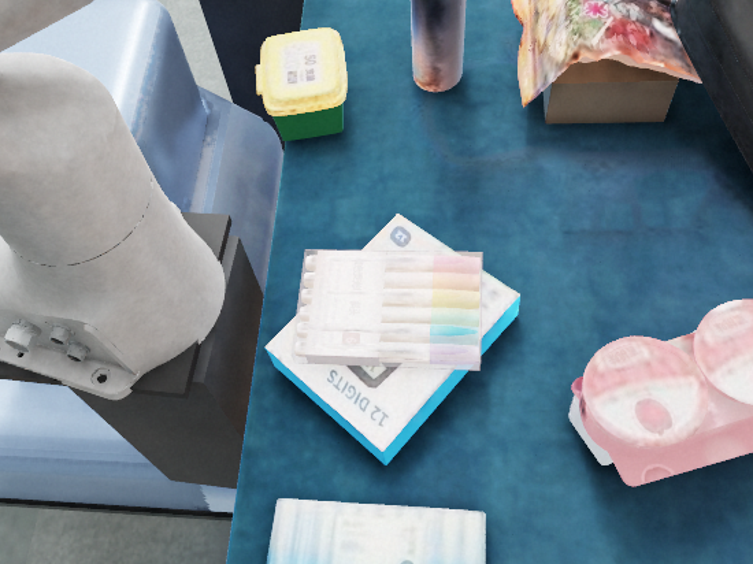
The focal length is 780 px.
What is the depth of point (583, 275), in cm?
61.0
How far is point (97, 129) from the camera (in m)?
0.456
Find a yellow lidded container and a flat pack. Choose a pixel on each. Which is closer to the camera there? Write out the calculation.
Yellow lidded container: at (304, 71), depth: about 67.7 cm
Flat pack: at (396, 553), depth: about 51.9 cm
Comparison: 51.9 < 67.7
Closer: flat pack
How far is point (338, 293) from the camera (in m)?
0.580
